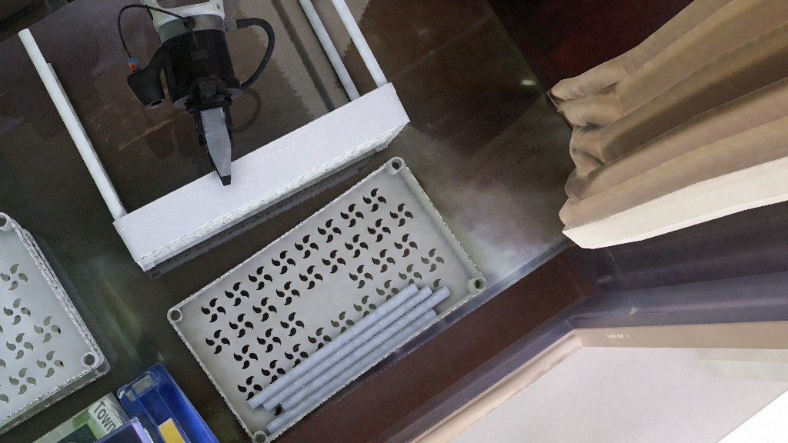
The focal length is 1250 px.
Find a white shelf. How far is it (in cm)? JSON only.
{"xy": [252, 184], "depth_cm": 138.9}
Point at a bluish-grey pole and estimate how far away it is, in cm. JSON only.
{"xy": [352, 372], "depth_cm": 156.3}
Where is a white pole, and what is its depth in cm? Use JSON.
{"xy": [365, 55], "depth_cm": 142.7}
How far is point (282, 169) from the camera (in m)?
1.40
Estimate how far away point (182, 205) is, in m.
1.38
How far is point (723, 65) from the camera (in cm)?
91.4
